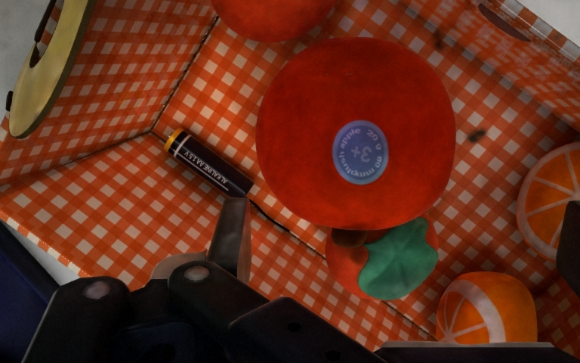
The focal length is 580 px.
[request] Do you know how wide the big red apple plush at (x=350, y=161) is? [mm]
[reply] 80 millimeters.
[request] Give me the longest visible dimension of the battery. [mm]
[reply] 50 millimeters.
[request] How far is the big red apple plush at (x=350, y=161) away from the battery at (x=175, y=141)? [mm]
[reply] 116 millimeters.
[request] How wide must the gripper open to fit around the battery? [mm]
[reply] 14 millimeters.
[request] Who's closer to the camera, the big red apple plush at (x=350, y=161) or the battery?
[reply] The big red apple plush.
